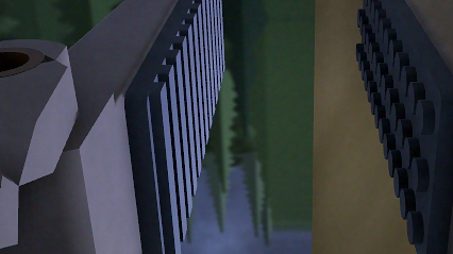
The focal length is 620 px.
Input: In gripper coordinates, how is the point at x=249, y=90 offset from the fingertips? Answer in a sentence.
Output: 0.7 centimetres to the left, 1.7 centimetres down and 0.7 centimetres forward to get there.
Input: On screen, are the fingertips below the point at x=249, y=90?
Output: No.
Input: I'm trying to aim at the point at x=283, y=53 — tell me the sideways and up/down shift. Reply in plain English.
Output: 0.1 centimetres to the left and 0.9 centimetres down in the gripper's frame.
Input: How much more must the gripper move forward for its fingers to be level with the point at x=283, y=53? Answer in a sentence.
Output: I'd say 0.7 centimetres.
